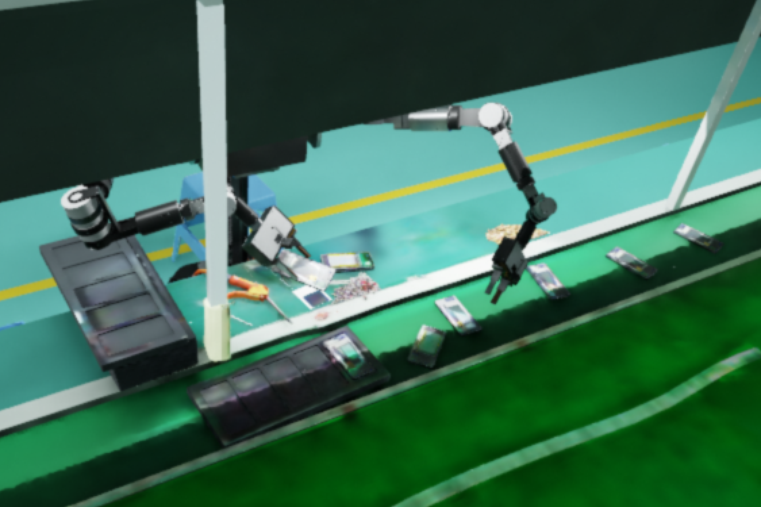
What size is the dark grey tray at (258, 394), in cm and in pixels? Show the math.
True size ~ 52.5 cm
Opposite edges: (203, 419), (372, 353)
Size in pixels = sqrt((372 - 203)**2 + (419 - 353)**2) = 181 px
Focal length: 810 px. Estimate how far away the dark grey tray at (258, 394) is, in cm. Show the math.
Distance = focal length * true size / size in pixels = 810 * 52.5 / 181 = 234.9 cm
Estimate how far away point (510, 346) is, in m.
2.421
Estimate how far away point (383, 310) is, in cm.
251.4
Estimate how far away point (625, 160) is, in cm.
324.7
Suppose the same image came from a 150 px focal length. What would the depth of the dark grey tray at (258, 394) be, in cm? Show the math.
Distance = focal length * true size / size in pixels = 150 * 52.5 / 181 = 43.5 cm
